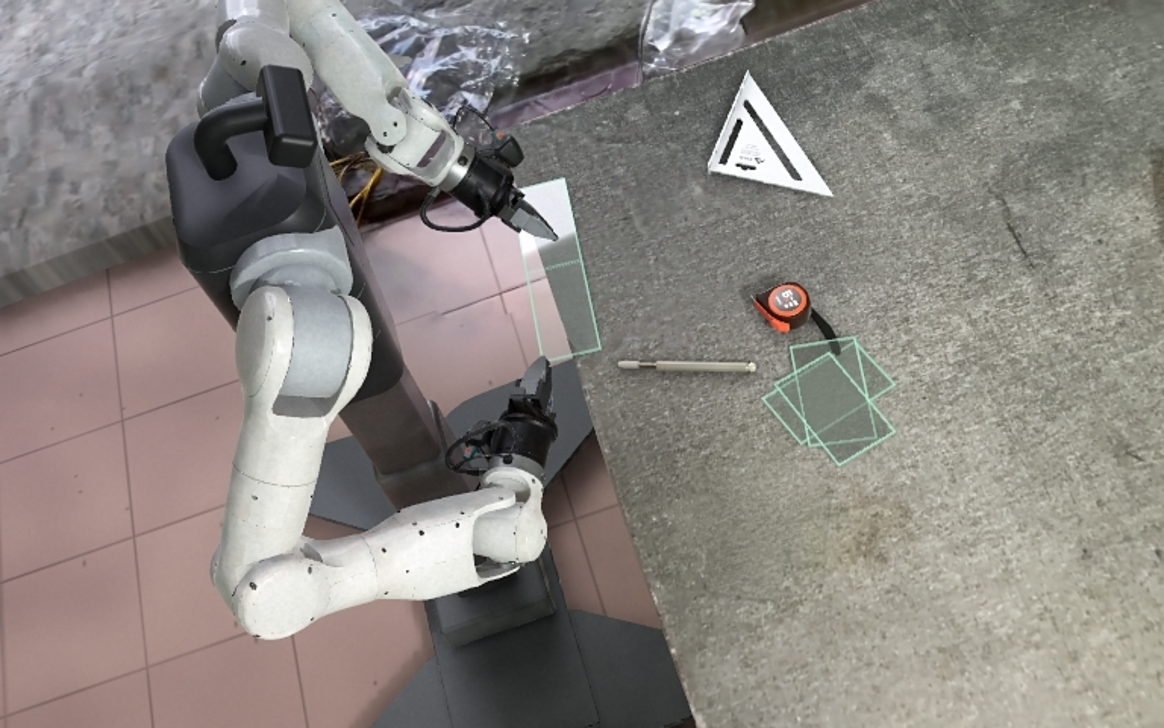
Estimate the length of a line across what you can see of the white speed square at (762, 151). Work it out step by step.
Physical size ≈ 11.5 cm
Edges: (729, 174), (789, 133)
Apparent size = √((789 - 729)² + (174 - 133)²) = 73 px
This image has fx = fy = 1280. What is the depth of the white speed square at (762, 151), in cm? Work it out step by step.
Distance from the camera = focal length × physical size / apparent size = 1280 × 11.5 / 73 = 201.6 cm
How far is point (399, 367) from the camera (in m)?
1.702
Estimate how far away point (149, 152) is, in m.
3.067
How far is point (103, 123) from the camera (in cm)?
310.3
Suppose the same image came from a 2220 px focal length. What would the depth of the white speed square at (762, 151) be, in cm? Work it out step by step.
Distance from the camera = focal length × physical size / apparent size = 2220 × 11.5 / 73 = 349.7 cm
